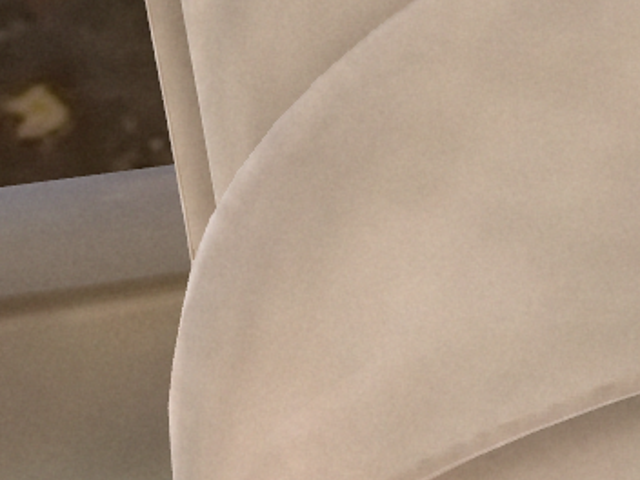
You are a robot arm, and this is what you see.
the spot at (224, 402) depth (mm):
45
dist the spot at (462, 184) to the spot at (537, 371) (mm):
7
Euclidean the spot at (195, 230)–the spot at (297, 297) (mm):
38
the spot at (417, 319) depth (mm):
34
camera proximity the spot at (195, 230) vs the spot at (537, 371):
spot at (537, 371)
